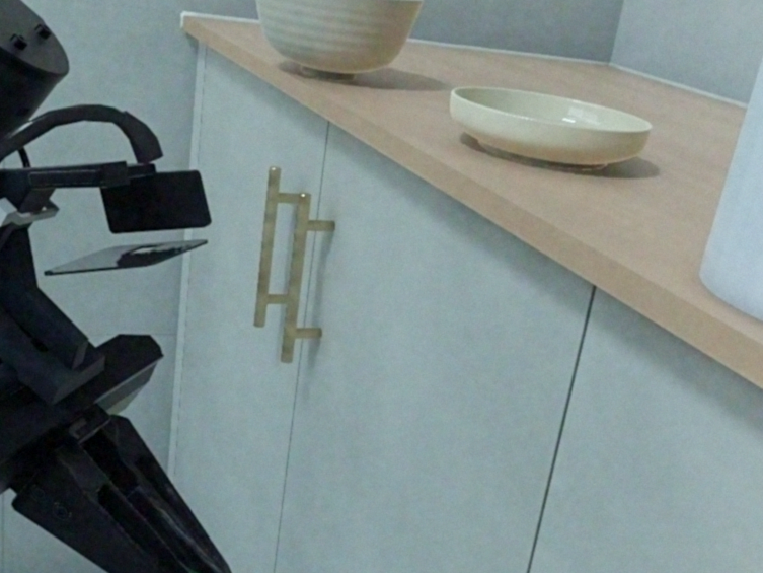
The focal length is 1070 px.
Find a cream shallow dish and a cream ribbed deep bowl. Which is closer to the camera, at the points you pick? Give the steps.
Cream shallow dish: at (621, 136), depth ≈ 69.0 cm
Cream ribbed deep bowl: at (365, 33), depth ≈ 87.9 cm
Depths: 69.0 < 87.9
Closer to the camera: cream shallow dish
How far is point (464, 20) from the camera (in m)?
1.375
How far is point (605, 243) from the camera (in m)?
0.539
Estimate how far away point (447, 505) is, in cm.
72.1
